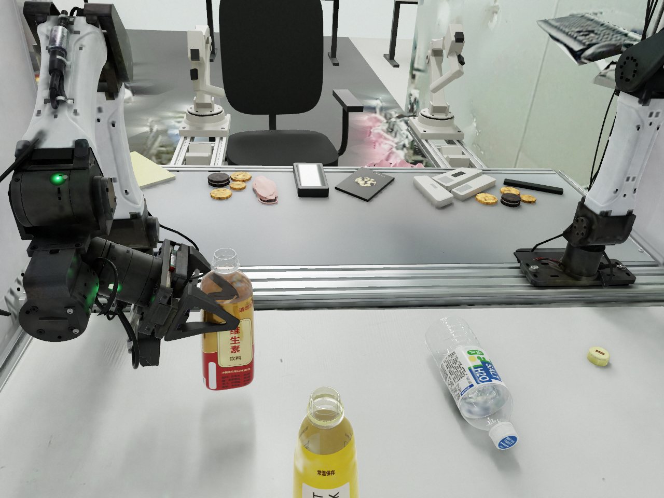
The dark booklet at (357, 185) farther than the brown tea bottle at (221, 357) by? -> 64.3 cm.
Looking at this photo, is the spot at pixel (473, 438) or the yellow bottle at (316, 467) farther from where the picture was taken? -> The spot at pixel (473, 438).
Can you tell if the spot at pixel (323, 179) is more than 200 cm away from the camera? Return a boolean. -> False
Which is nearest the camera out of the black bar at (556, 191) and the clear empty bottle at (458, 355)? -> The clear empty bottle.
How far off is the black rectangular slab at (311, 184) from whoever took this picture? -> 121.1 cm.
Okay, the spot at pixel (254, 135) versus the spot at pixel (29, 198): which one's closer to the camera? -> The spot at pixel (29, 198).
